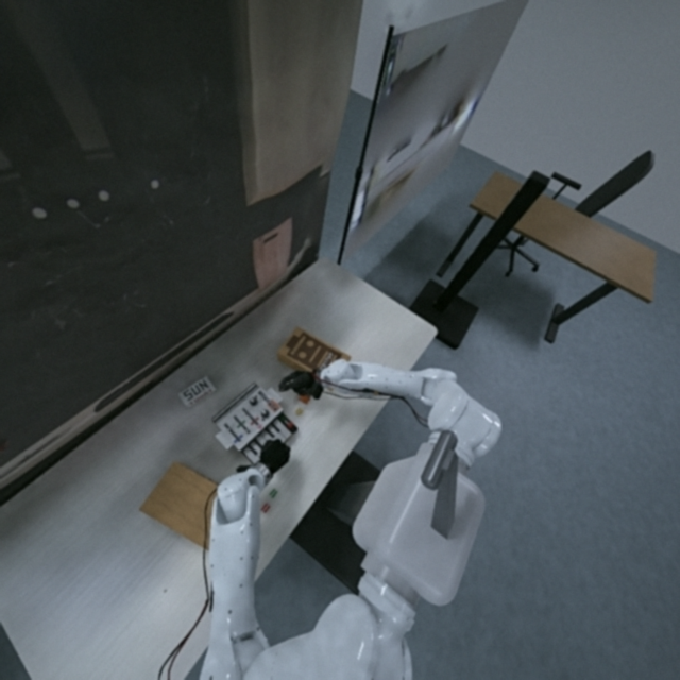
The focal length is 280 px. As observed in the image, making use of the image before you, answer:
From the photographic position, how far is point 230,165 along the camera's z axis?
2.606ft

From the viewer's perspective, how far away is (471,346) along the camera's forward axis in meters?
2.30

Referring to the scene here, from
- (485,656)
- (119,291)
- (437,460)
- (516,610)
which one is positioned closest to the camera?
(437,460)

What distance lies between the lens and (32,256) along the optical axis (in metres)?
0.56

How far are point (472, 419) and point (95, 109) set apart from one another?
930mm

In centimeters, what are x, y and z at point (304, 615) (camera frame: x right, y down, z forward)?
(-17.5, 135.5, 137.2)

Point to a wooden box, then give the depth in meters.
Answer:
(283, 354), 1.127 meters

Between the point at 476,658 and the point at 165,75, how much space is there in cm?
249.5

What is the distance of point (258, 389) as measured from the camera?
1.04m

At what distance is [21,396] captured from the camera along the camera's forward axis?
71.8cm

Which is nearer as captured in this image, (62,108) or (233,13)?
(62,108)

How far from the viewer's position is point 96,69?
1.567 feet

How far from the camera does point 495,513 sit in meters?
1.72

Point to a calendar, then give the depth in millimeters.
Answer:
(191,392), 1042 millimeters

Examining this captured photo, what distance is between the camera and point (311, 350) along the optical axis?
1.15 metres

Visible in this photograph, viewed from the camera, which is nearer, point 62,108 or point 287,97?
point 62,108

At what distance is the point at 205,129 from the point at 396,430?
178.8 cm

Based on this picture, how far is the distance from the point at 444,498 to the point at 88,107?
89.3cm

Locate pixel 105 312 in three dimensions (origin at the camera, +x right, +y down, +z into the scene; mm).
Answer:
(-641, -74, 764)
